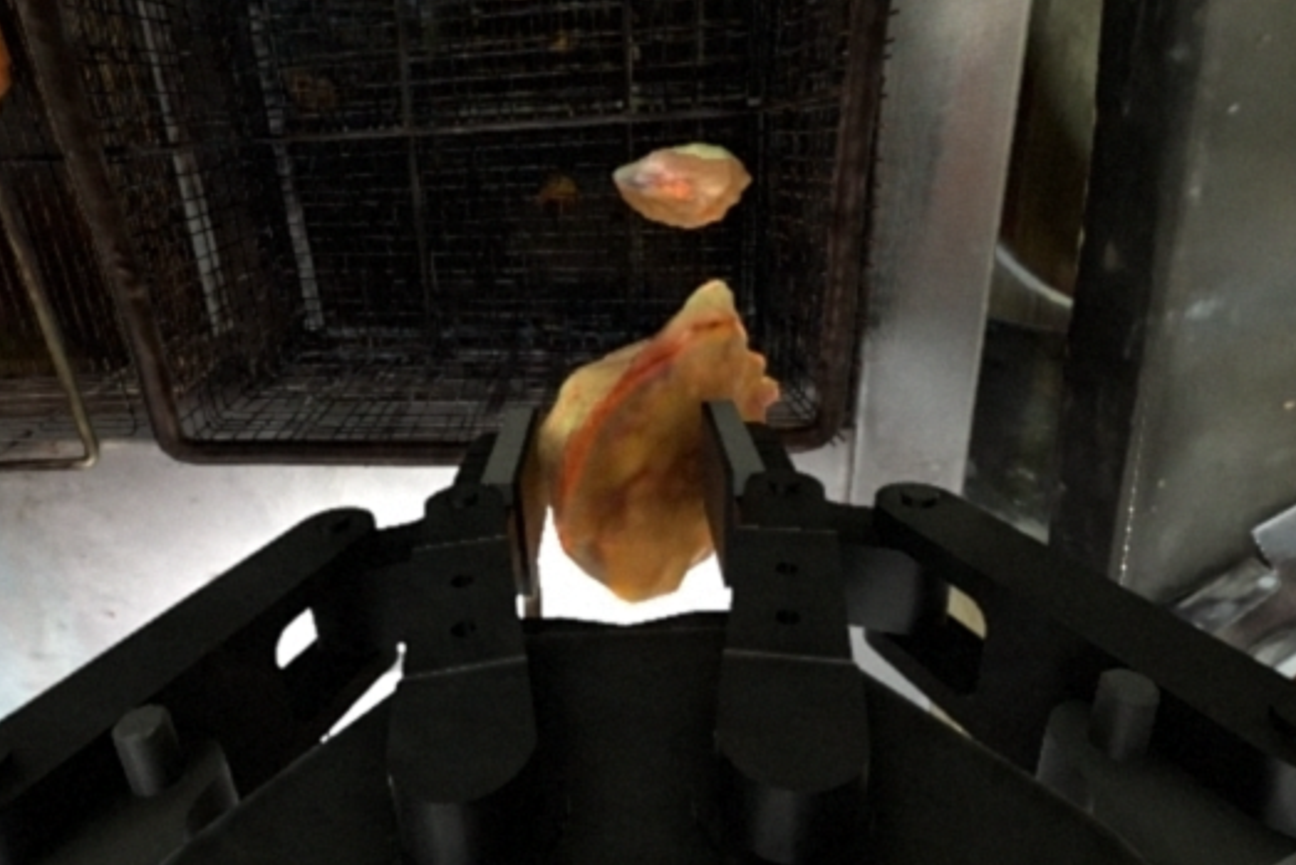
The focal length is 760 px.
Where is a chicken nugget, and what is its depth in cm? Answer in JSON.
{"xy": [667, 192], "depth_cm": 32.6}
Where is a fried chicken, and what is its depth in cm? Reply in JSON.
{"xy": [630, 427], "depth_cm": 14.2}
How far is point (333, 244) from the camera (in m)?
0.381
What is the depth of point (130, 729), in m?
0.075
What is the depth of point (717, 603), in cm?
40.8
